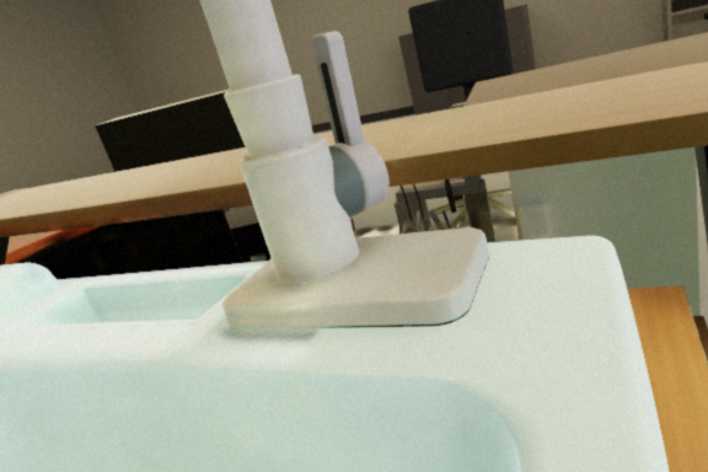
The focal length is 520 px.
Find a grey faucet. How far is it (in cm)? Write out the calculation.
Location: (430, 271)
Edge pixels: (226, 297), (482, 273)
Size in the image = √((482 - 226)² + (297 - 273)²) = 257 px
Actual size ≈ 8.2 cm
Distance = focal length · actual size / size in the image = 520 · 8.2 / 257 = 16.6 cm
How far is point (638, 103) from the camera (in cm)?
26.7
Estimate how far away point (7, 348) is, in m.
0.19
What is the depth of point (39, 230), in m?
0.40
